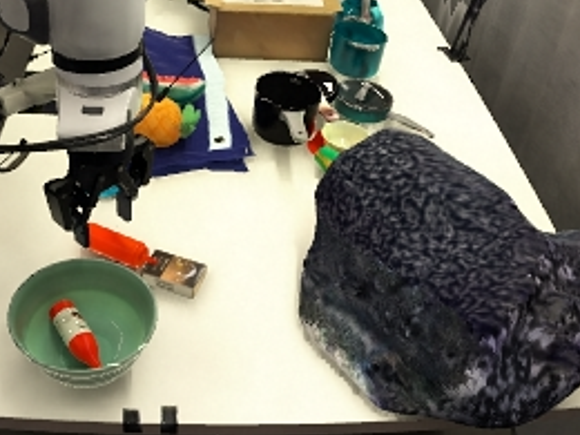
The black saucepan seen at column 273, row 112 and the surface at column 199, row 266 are 33.1 cm apart.
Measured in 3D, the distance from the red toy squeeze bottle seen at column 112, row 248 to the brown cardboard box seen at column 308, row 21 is 68.0 cm.
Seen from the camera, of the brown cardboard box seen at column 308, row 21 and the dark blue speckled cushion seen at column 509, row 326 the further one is the brown cardboard box.
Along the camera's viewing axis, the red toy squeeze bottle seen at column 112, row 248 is 91.1 cm out.
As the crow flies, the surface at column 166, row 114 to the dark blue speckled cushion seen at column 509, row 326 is 60.0 cm.
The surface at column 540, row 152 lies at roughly 162.1 cm from the camera.
